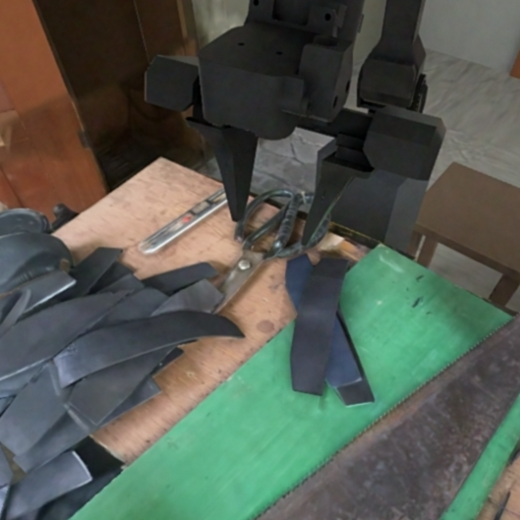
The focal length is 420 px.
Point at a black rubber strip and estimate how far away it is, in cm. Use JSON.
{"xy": [323, 283], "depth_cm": 45.8}
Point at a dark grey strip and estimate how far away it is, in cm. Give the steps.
Location: (90, 356)
Edges: (56, 365), (227, 317)
Size in pixels = √((227 − 56)² + (365 − 317)²) = 178 px
Real size ≈ 16.0 cm
Depth = focal length × real size / size in pixels = 420 × 16.0 / 178 = 37.8 cm
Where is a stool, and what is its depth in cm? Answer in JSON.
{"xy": [452, 214], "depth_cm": 106.8}
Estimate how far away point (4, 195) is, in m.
1.33
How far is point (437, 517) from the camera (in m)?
0.32
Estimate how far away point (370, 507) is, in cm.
32.4
